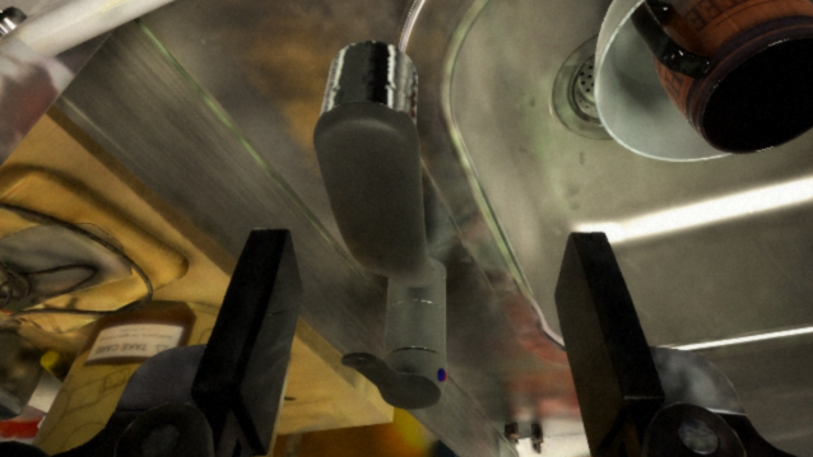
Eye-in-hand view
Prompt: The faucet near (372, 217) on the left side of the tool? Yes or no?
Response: yes

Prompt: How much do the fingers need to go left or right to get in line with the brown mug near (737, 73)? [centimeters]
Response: 24.1 cm to the right

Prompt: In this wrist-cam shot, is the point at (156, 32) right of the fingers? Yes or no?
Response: no

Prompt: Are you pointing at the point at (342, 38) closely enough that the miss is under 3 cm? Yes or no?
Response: no

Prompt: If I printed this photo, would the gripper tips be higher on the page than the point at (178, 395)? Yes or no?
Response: yes

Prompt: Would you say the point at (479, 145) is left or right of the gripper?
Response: right

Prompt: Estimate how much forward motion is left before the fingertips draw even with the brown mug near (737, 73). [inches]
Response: around 11.4 in

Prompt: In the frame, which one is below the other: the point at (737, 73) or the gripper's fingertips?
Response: the gripper's fingertips

